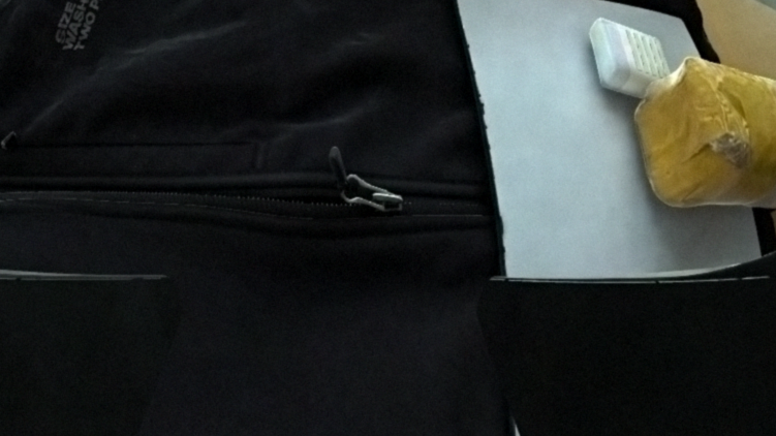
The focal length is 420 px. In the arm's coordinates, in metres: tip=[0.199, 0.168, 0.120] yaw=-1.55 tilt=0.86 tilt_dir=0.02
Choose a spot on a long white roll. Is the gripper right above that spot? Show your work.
Long white roll: pixel (734, 148)
Going straight down, the gripper lands at: (330, 307)
Gap right in the image ≈ 0.173 m
Gap up in the image ≈ 0.046 m
Image right, in the arm's axes = (cos(yaw), sin(yaw)) = (cos(-1.55), sin(-1.55)) = (0.021, -1.000)
Image up, in the arm's axes = (-sin(yaw), cos(yaw)) = (1.000, 0.021)
Move = gap right × image right + gap up × image up = 0.173 × (0.021, -1.000) + 0.046 × (1.000, 0.021) = (0.050, -0.172) m
Target = tip + move = (0.199, 0.168) + (0.050, -0.172) = (0.249, -0.004) m
Distance to move = √(0.050² + (-0.172)²) = 0.179 m
Lined up (within 0.02 m)? 0.179 ≥ 0.02, so no
